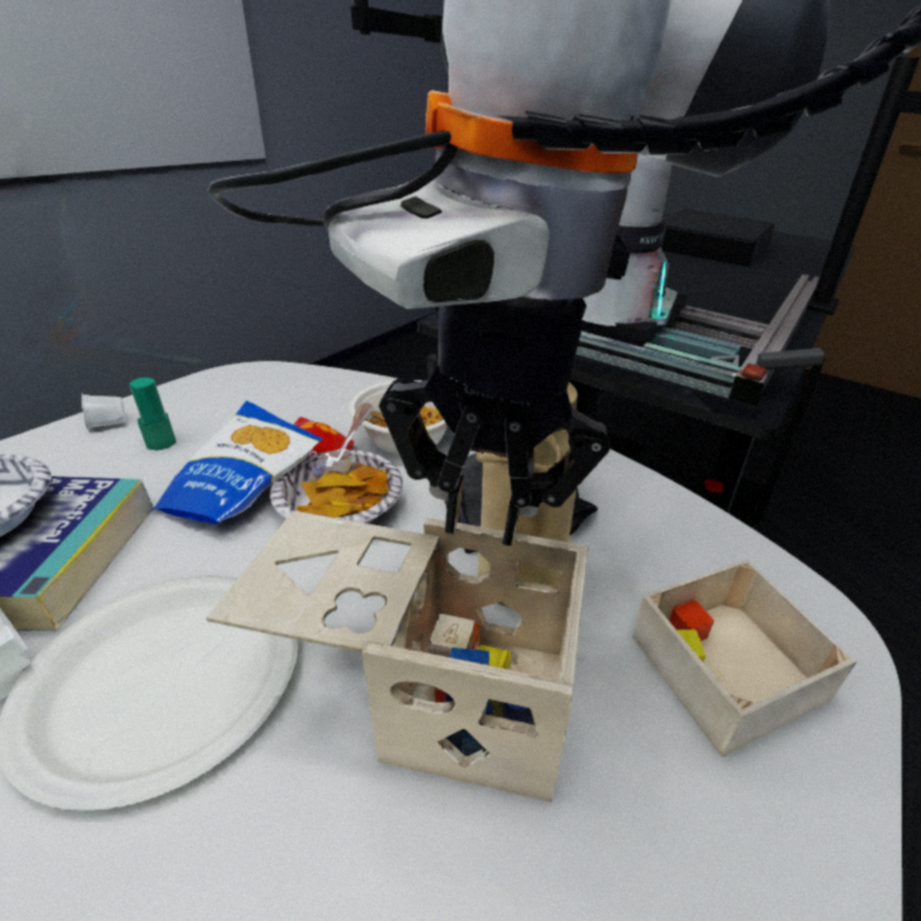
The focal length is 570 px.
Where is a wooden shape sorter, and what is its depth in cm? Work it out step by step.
Pixel: (269, 590)
Edge pixels: (211, 610), (574, 674)
Size in the image = √((574 - 211)² + (674 - 610)²) = 369 px
Actual size ≈ 25.8 cm
Depth = focal length · actual size / size in the image = 570 · 25.8 / 369 = 39.9 cm
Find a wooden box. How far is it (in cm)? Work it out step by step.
Pixel: (782, 649)
Edge pixels: (675, 694), (796, 604)
Size in the image = √((796 - 675)² + (694 - 604)²) = 151 px
Actual size ≈ 14.4 cm
Depth = focal length · actual size / size in the image = 570 · 14.4 / 151 = 54.4 cm
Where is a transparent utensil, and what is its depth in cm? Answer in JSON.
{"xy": [333, 458], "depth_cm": 72.6}
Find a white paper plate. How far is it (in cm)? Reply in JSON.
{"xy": [77, 729], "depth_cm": 45.6}
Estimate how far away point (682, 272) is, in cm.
127.2
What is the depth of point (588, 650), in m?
0.549
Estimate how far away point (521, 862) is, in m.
0.399
